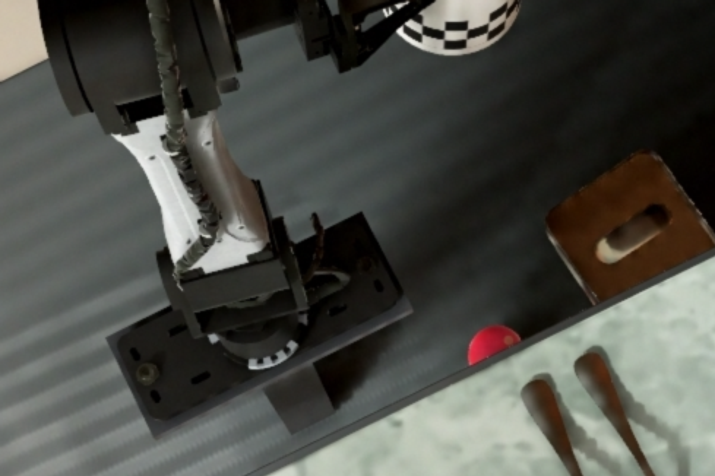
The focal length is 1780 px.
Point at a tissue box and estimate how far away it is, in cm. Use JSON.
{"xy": [611, 243], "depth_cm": 156.3}
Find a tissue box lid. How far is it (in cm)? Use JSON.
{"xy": [642, 173], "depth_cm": 156.4}
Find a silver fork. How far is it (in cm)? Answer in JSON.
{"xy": [551, 424], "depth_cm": 128.3}
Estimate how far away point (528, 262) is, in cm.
163.9
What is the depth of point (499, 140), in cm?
166.7
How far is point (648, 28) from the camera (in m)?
1.69
